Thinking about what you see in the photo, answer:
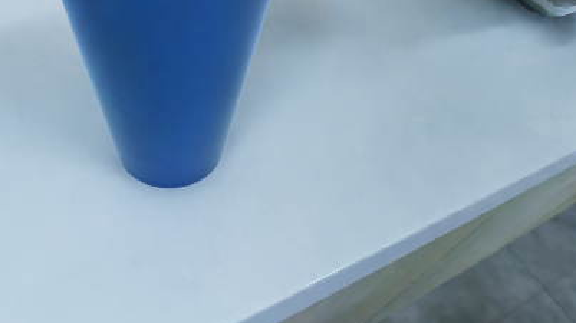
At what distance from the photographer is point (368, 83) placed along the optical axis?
0.30 metres

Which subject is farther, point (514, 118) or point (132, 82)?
point (514, 118)

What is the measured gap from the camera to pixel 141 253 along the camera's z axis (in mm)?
201

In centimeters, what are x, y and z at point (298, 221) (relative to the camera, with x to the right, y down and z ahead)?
(0.4, 3.0, 22.9)

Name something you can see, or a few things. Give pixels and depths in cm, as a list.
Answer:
- tray (529,0): 40.7 cm

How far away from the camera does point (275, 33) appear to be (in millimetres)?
317

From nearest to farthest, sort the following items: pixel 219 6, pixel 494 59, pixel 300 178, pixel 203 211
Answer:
pixel 219 6 → pixel 203 211 → pixel 300 178 → pixel 494 59

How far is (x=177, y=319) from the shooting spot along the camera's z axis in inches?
7.44

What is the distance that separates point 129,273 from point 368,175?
0.14m

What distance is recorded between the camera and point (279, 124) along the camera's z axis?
265 mm

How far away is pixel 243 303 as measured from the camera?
0.20 metres

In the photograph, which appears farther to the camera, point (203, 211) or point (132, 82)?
point (203, 211)

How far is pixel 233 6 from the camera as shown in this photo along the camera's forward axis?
129 millimetres

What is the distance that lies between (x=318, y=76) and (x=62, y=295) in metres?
0.20

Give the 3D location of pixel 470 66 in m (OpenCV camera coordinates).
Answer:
(0.141, -0.076, 0.342)

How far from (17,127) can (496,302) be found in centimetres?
126.2

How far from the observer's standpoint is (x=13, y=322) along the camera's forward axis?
17.3 cm

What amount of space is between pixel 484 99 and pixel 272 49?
0.520 feet
